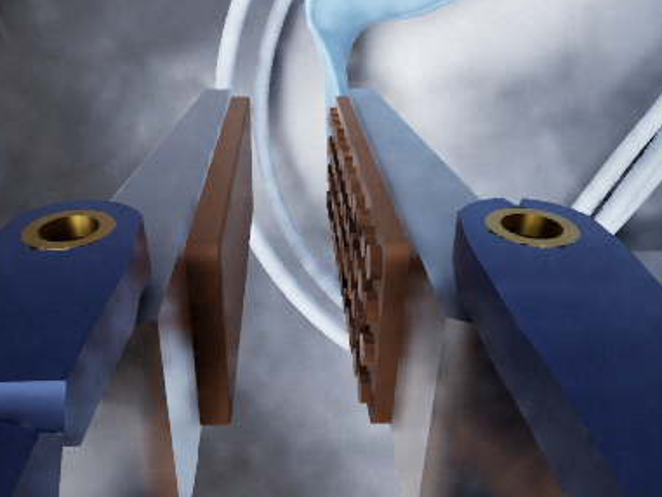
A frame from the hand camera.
Prompt: Any idea how far the surface at [172, 54] is from the surface at [643, 171]? Roughly is fine.
Response: Somewhere around 7 in.

Prompt: If I'm looking through this camera, how far away is the surface at [402, 46]? Roughly is fine.
Response: That's 8 in.

Prompt: The surface at [225, 77]: how much farther than the surface at [643, 171]? Roughly is fine.
Response: Roughly 2 in.

Prompt: How far is the surface at [183, 63] from where the picture was taken? Roughly is fine.
Response: Estimated at 9 in.

Prompt: Depth estimate for the surface at [421, 92], please. Roughly is fine.
Response: Maybe 8 in.

